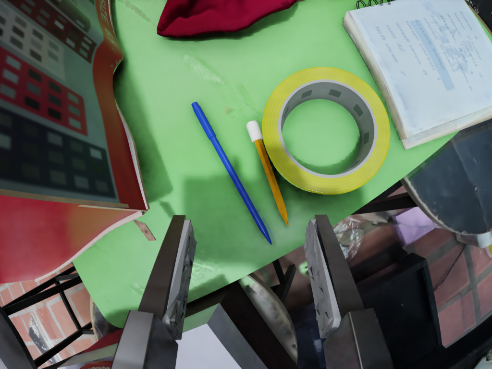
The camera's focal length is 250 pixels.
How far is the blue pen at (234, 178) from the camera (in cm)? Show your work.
Real size ≈ 16.1 cm
Edge pixels: (193, 102), (270, 244)
Size in pixels = √((270 - 193)² + (244 - 102)²) = 162 px
Depth = focal length × real size / size in pixels = 250 × 16.1 / 162 = 24.8 cm
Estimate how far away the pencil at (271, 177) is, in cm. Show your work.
Real size ≈ 10.1 cm
Edge pixels: (250, 121), (288, 221)
Size in pixels = √((288 - 250)² + (221 - 121)²) = 107 px
Depth = focal length × real size / size in pixels = 250 × 10.1 / 107 = 23.6 cm
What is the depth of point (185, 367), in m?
0.17
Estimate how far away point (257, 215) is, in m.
0.24
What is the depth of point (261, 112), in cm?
24.3
